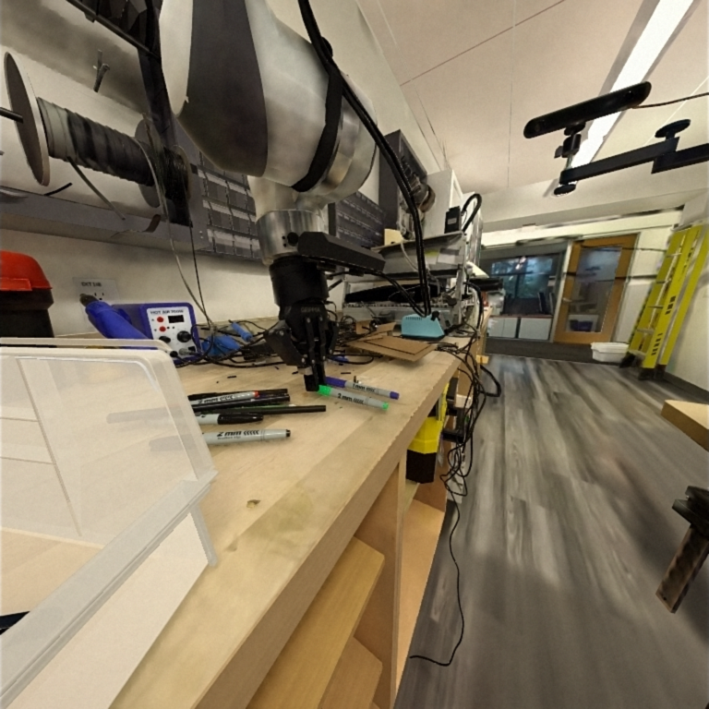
Relative to the camera, is the blue hot air gun handle near (124, 330) nearer than the long black pen near (220, 405)?
[a] Yes [b] No
Answer: [b]
Relative to the camera, is the surface at (274, 198) nearer than the surface at (280, 174)?
[a] No [b] Yes
Answer: [a]
Relative to the camera, is the black capped grey marker near (282, 434) nearer than the surface at (356, 614)?
[a] Yes [b] No
Answer: [a]
Relative to the camera, is the surface at (482, 533) nearer than the surface at (250, 520)?
[a] Yes [b] No
Answer: [b]
Relative to the camera, is the surface at (317, 42) nearer than the surface at (381, 173)?
[a] No [b] Yes
Answer: [b]
From the blue hot air gun handle near (124, 330), how far is the long black pen near (220, 405)?
[a] 21.3 cm [b] 29.9 cm [c] 42.1 cm [d] 59.2 cm
Answer: [b]
distance the surface at (482, 533) and the black capped grey marker near (282, 434)
[a] 80.0 cm [b] 130.4 cm
Answer: [b]
